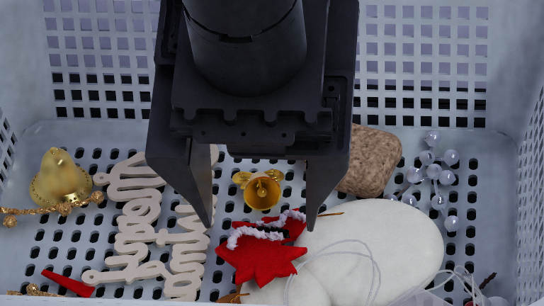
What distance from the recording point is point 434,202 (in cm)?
100.5

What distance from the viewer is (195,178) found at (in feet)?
3.04

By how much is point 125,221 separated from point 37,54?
0.385 feet

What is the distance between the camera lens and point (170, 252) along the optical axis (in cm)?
100.1

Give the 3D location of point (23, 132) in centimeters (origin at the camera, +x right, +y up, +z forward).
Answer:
(-14.7, 1.2, 106.9)

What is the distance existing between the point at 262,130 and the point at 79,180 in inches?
7.34

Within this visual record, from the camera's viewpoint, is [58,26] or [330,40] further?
[58,26]

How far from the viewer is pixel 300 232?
98.4 cm

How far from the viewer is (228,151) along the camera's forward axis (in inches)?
35.26

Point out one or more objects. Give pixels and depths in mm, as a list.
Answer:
- light string (486,301): 934 mm
- small gold bell ornament (263,193): 1014 mm
- cream wooden ornament (193,272): 986 mm
- gold sprig ornament (95,199): 1028 mm
- beaded sprig ornament (434,173): 1017 mm

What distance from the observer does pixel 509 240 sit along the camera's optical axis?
3.237 ft

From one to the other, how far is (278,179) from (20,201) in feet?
0.49

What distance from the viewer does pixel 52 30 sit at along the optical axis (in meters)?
1.04

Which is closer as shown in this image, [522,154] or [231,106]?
[231,106]

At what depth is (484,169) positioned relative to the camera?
103.2 centimetres

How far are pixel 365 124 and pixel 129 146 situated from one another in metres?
0.14

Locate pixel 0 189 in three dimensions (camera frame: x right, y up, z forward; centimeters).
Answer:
(-15.6, -2.1, 103.3)

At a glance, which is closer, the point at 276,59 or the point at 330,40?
the point at 276,59
